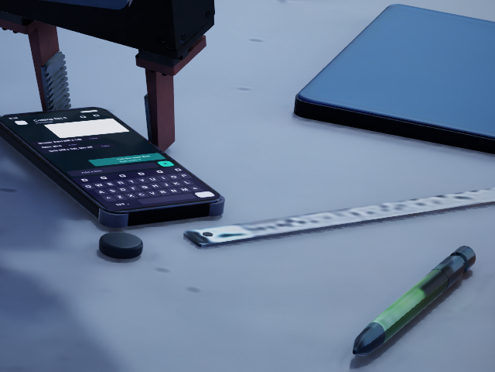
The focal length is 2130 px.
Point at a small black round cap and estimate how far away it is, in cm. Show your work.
Location: (108, 242)
Edge pixels: (99, 245), (143, 245)
Span in the image = 143 − 99 = 44 px
Physical span ≈ 2.3 cm
Distance = focal length × physical span / span in the image = 2130 × 2.3 / 44 = 111.3 cm
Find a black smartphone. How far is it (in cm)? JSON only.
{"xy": [151, 180], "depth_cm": 121.3}
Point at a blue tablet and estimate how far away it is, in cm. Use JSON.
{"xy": [435, 51], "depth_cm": 149.0}
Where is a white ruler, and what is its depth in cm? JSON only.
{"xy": [267, 225], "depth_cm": 118.7}
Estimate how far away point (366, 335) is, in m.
1.038
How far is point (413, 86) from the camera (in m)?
1.411
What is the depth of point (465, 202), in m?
1.248
